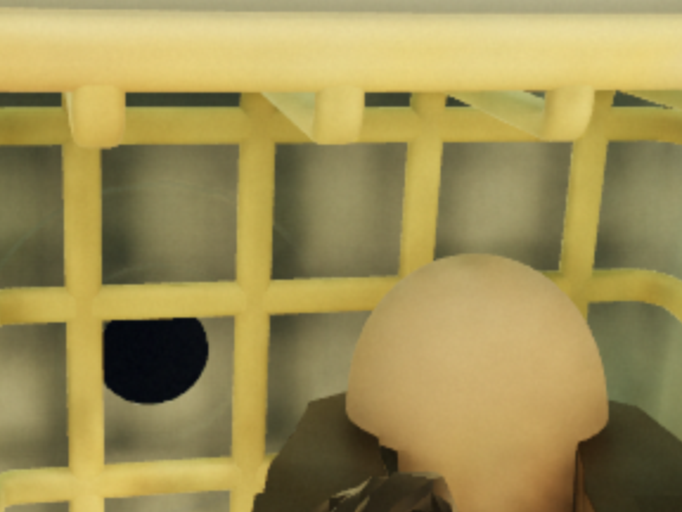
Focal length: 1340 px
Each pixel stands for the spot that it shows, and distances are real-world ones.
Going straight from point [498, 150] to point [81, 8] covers 9 centimetres.
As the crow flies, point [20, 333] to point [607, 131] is 9 centimetres.
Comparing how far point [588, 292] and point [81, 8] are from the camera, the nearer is point [81, 8].
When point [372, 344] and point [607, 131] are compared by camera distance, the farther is point [607, 131].
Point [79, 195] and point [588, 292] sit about 8 centimetres from each other.
